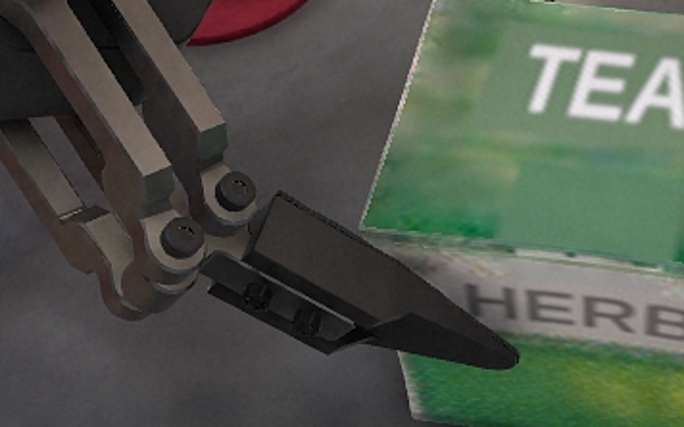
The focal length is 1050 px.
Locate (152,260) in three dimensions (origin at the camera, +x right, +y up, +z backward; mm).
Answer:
(-29, -7, -168)

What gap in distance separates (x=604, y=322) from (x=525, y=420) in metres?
0.050

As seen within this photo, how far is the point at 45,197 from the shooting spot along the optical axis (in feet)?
0.624

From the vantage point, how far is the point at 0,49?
0.173 m

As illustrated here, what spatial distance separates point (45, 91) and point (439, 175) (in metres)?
0.071

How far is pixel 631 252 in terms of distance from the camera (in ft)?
0.598

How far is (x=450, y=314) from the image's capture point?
0.643 ft

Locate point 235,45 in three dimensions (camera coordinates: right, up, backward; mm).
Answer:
(-34, 55, -356)

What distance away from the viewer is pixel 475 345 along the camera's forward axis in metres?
0.200

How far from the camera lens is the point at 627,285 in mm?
188

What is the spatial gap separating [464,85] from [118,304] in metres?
0.083

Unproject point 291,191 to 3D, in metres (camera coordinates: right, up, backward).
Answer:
(-0.014, 0.006, -0.311)

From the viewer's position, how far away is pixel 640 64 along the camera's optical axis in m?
0.214

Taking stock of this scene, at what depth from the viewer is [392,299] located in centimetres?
18.8

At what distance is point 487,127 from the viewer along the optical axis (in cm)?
20.8
